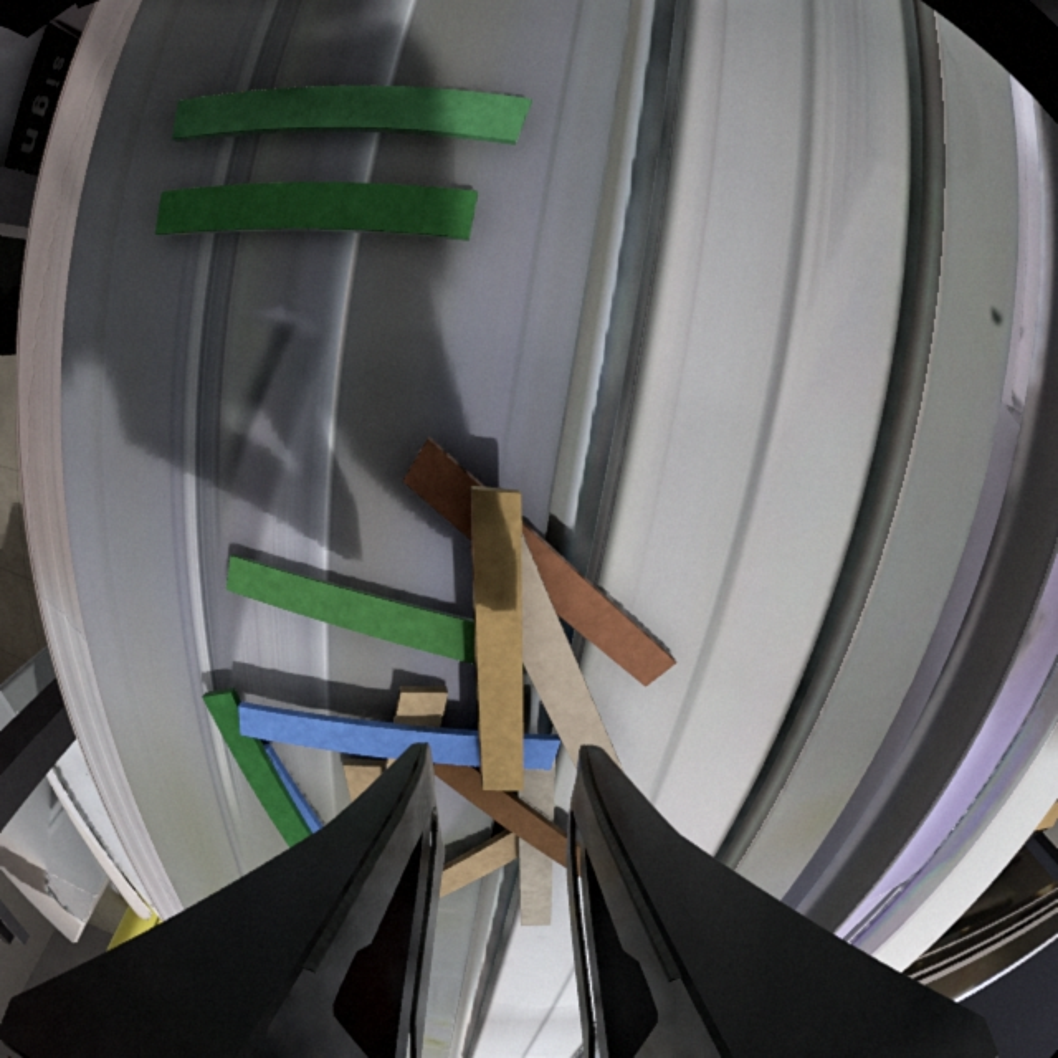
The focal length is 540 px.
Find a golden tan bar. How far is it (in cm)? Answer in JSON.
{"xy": [501, 693], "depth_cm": 12.4}
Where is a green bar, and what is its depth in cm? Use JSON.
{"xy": [240, 581], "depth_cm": 12.0}
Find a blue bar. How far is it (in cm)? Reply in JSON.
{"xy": [467, 744], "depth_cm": 13.3}
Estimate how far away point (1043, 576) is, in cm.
12.1
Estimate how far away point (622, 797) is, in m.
0.07
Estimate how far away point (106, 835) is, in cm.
70.6
